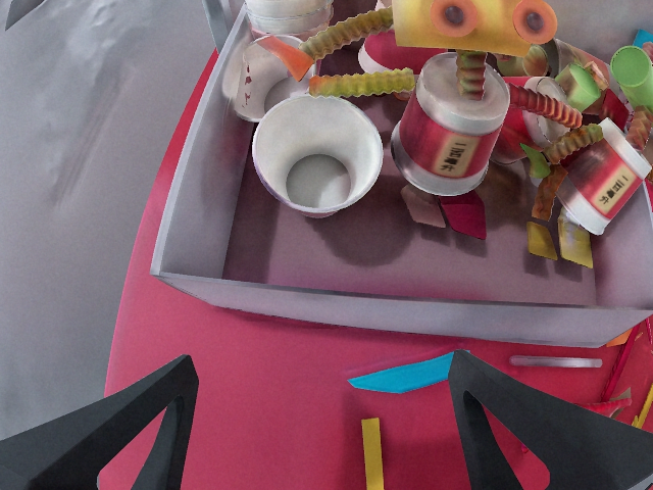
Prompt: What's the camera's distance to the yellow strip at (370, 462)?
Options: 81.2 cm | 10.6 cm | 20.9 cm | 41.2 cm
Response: 20.9 cm

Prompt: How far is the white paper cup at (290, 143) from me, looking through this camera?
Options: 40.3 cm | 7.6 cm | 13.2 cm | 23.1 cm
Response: 23.1 cm

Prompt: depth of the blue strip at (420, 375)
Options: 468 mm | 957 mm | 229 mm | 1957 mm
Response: 229 mm

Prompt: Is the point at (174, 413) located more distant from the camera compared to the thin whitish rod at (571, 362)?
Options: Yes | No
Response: No

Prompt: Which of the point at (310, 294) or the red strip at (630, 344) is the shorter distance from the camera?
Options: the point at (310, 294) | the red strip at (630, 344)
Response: the point at (310, 294)

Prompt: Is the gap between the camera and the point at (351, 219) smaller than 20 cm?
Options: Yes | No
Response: No

